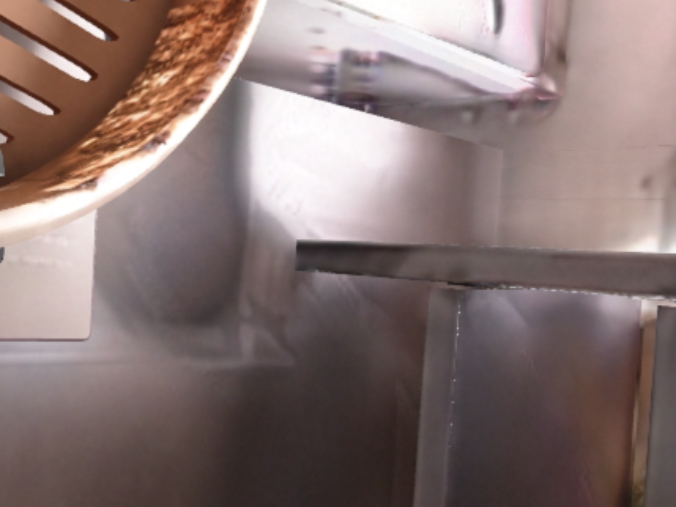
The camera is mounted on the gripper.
Operator: How do the point at (139, 84) and the steel shelf rack @ (550, 369) compare, which is closer to the camera? Return JSON.
Robot: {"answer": "point at (139, 84)"}
Operator: Of the point at (426, 14) and the point at (623, 347), is the latter farther from the camera? Return JSON.
Robot: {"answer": true}
Operator: Out of the point at (563, 279) and the point at (561, 422), which is closer in? Return JSON.
Robot: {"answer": "point at (563, 279)"}
Operator: The point at (574, 303): less than 11 inches from camera? Return JSON.
Robot: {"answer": false}
Operator: If I drew a straight line from the steel shelf rack @ (550, 369) to the point at (623, 347), how long would it be? Use inches. Return JSON.
Robot: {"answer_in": 4.9}
Operator: How far is the point at (470, 414) located from the point at (561, 422)? Use inches. Return JSON.
Robot: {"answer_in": 5.1}
Operator: please estimate depth for the point at (470, 414)
Use inches. Return JSON.
Robot: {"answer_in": 22.4}
